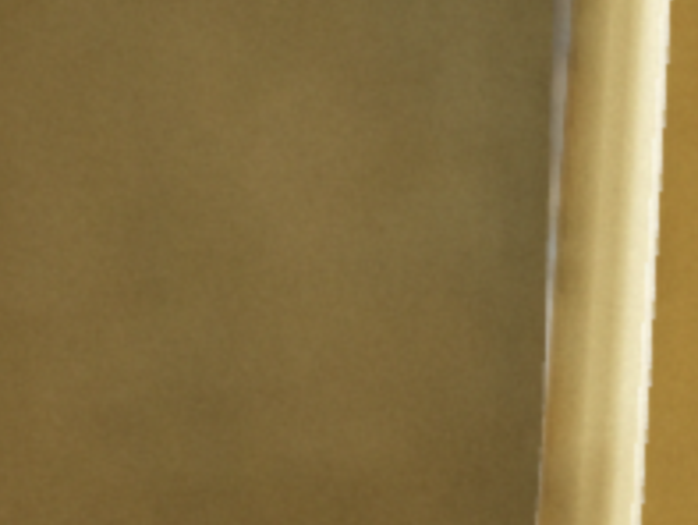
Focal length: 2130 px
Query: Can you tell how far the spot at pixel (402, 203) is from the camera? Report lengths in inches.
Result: 9.0 inches.
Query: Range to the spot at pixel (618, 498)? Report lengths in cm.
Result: 7.6 centimeters.
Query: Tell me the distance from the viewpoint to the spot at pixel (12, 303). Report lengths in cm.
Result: 25.3 centimeters.
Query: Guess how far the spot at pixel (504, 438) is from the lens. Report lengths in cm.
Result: 21.9 centimeters.
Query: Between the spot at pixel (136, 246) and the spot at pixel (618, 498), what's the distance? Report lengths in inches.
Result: 6.8 inches.
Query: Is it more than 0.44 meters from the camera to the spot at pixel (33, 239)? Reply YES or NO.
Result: NO.
